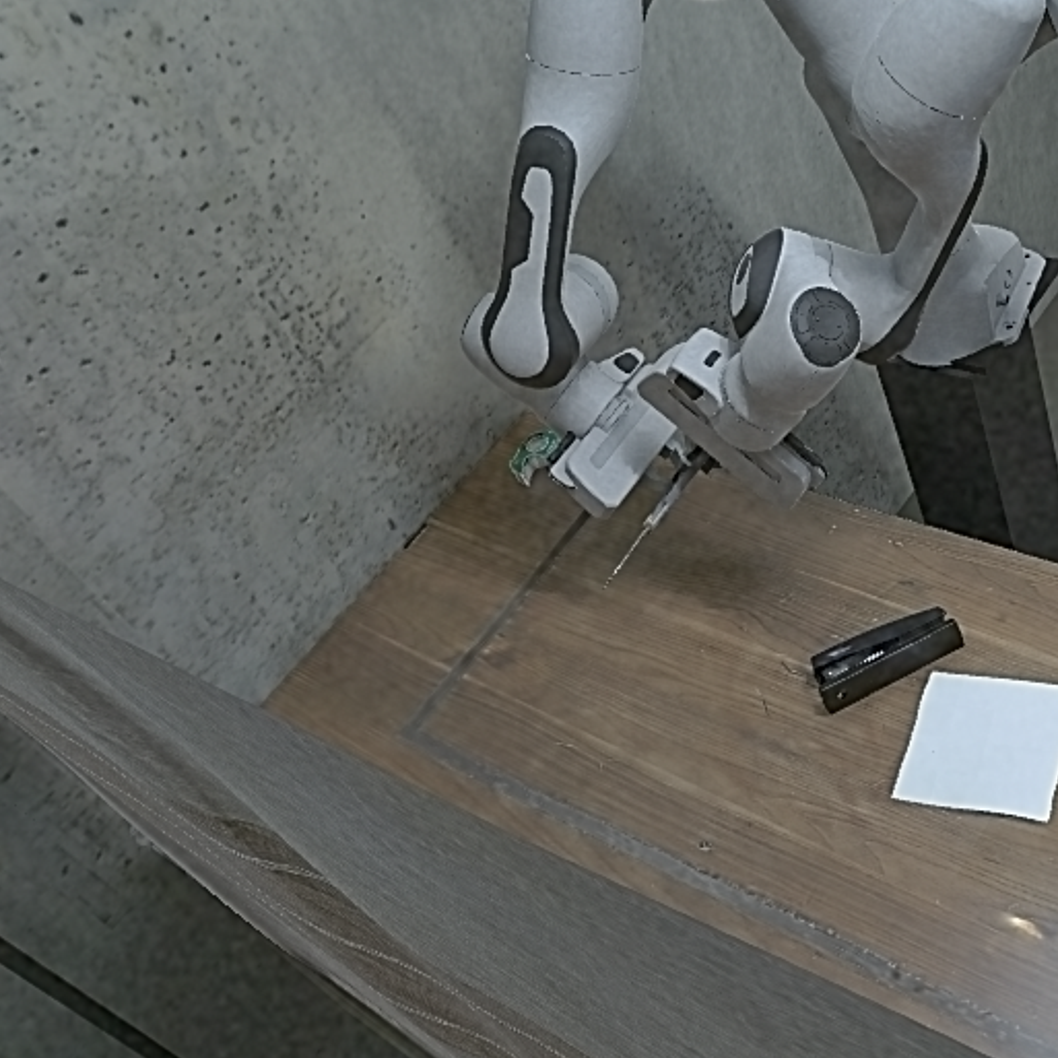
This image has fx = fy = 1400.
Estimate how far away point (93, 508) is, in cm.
148.5
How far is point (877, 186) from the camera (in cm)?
156.8
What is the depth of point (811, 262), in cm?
126.6
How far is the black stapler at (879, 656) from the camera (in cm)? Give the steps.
Actual size ≈ 15.2 cm
Edge pixels: (819, 687), (954, 619)
Size in pixels = √((954 − 819)² + (687 − 619)²) = 151 px
Depth = focal length × actual size ÷ size in pixels = 1400 × 15.2 ÷ 151 = 140.9 cm
